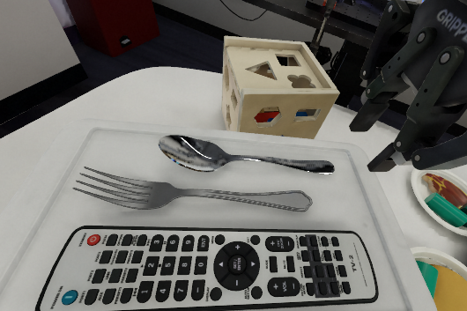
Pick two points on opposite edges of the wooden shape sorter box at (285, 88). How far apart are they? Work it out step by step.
True size: about 19.5 cm
Opposite edges: (222, 83), (340, 93)
Size in the image = sqrt((340 - 222)^2 + (93 - 83)^2) = 118 px
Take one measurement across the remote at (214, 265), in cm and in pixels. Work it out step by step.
True size: about 20.5 cm
Opposite edges: (49, 274), (370, 257)
Size in the image = sqrt((370 - 49)^2 + (274 - 257)^2) = 321 px
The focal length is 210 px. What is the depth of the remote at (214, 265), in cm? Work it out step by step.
Distance from the camera = focal length * true size / size in the image = 210 * 20.5 / 321 = 13.4 cm
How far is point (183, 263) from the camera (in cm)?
13.4
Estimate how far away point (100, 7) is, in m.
1.40
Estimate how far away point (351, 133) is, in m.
0.48
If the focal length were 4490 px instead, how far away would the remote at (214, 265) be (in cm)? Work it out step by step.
Distance from the camera = focal length * true size / size in the image = 4490 * 20.5 / 321 = 286.7 cm
